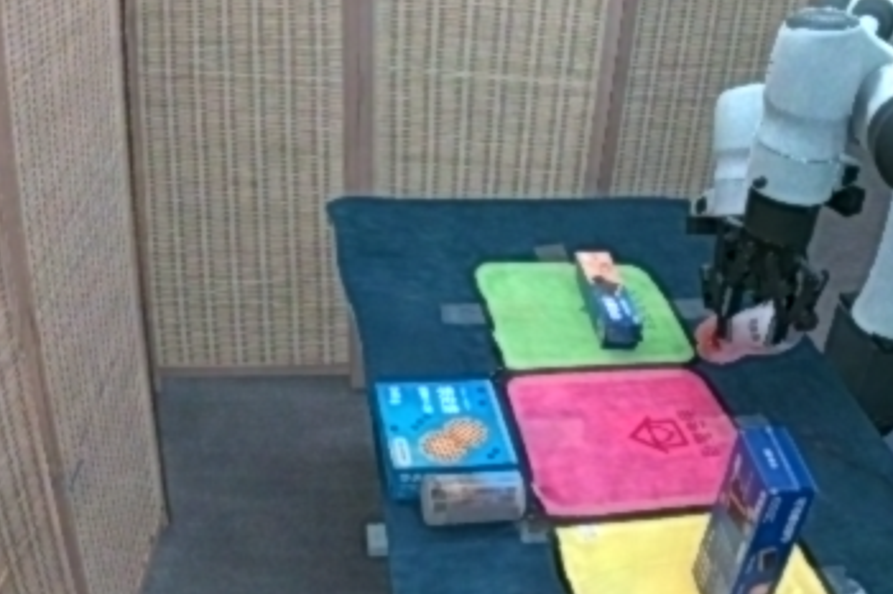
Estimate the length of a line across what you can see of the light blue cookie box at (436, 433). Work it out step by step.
True size: about 15.5 cm
Opposite edges: (380, 444), (504, 422)
Size in pixels = sqrt((504 - 380)^2 + (444 - 422)^2) = 126 px
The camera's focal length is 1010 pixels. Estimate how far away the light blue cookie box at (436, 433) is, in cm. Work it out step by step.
Distance = focal length * true size / size in pixels = 1010 * 15.5 / 126 = 124.2 cm
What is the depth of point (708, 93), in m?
2.182
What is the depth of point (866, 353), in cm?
153.2
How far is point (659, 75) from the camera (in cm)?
213.3
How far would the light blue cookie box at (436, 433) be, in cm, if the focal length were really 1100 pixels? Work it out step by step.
Distance = focal length * true size / size in pixels = 1100 * 15.5 / 126 = 135.3 cm
